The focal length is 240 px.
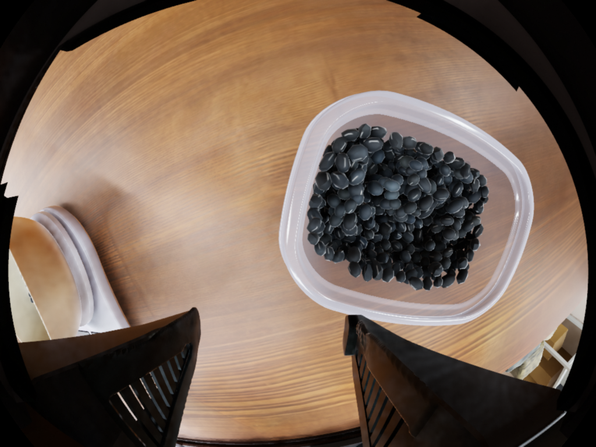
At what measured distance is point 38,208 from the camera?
7.20 inches

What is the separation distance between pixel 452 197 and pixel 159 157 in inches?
9.17

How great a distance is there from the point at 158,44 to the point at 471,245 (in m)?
0.31

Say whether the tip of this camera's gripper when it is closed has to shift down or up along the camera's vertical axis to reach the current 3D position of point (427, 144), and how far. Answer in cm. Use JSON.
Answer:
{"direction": "up", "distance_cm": 8.9}

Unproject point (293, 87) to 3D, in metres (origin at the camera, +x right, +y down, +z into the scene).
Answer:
(-0.003, -0.103, 0.160)

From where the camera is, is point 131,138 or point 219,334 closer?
point 131,138

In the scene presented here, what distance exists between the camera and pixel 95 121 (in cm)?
16.2

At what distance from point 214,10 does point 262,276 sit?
0.24 meters

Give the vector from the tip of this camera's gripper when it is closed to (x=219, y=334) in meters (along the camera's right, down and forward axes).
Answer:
(-0.068, 0.070, 0.125)

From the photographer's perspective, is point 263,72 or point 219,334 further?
point 219,334

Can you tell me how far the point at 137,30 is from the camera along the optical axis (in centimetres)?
13.9

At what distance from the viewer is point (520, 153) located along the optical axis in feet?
0.54

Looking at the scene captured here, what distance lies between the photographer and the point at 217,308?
0.677 ft

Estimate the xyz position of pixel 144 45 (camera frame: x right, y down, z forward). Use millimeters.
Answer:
(-143, -166, 145)

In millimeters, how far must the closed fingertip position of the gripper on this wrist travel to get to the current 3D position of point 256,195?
113

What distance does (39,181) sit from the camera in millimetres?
174

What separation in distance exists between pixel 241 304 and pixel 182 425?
1.078 feet

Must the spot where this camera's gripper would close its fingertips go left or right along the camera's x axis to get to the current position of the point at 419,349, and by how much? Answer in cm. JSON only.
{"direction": "right", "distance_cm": 4.0}

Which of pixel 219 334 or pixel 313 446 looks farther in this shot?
pixel 313 446

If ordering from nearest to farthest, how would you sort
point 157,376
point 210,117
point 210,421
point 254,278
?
point 157,376 < point 210,117 < point 254,278 < point 210,421

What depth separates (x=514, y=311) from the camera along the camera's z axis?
214 millimetres

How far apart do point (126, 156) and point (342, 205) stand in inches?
7.54

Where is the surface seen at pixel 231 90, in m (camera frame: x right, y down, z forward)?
(-0.051, -0.103, 0.160)

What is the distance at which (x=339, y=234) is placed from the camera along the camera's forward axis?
0.16 m

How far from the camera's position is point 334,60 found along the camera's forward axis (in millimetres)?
154

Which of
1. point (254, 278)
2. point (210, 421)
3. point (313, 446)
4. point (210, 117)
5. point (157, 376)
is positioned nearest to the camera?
point (157, 376)

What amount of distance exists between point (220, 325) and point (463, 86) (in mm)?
323
